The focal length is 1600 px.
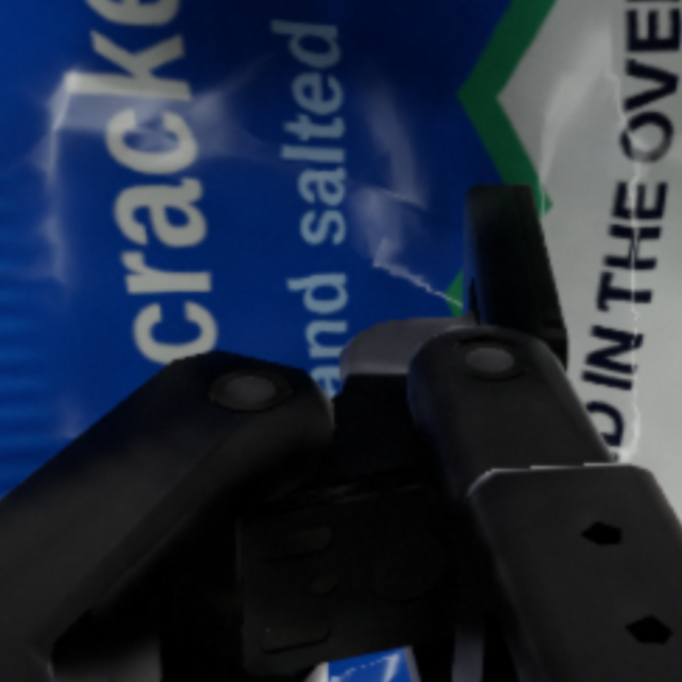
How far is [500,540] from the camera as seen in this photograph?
96mm

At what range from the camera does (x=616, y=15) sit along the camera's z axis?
0.171 meters

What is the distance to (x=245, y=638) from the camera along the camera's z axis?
0.120 m

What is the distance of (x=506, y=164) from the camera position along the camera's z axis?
0.587 ft

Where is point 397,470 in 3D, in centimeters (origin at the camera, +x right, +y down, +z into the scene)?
(0.4, 0.9, 11.9)

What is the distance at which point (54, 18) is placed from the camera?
16.2cm

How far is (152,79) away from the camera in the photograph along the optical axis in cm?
16.5

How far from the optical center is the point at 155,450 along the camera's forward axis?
111 mm

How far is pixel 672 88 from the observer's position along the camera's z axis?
17.4cm

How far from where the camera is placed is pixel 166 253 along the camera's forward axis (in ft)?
0.559

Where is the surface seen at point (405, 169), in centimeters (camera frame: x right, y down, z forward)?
(0.7, -1.9, 17.7)

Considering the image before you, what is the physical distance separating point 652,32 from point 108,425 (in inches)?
3.39

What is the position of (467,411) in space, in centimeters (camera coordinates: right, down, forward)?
(0.9, 0.5, 11.5)
